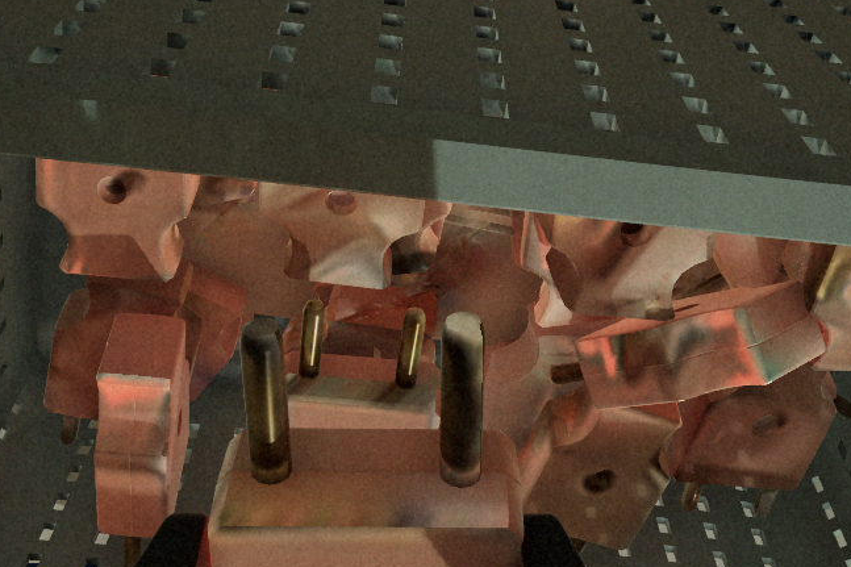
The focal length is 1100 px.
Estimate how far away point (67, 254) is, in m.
0.228
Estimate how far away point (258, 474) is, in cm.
11.0
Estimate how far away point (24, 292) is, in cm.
29.6
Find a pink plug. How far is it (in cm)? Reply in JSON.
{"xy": [287, 537], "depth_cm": 10.6}
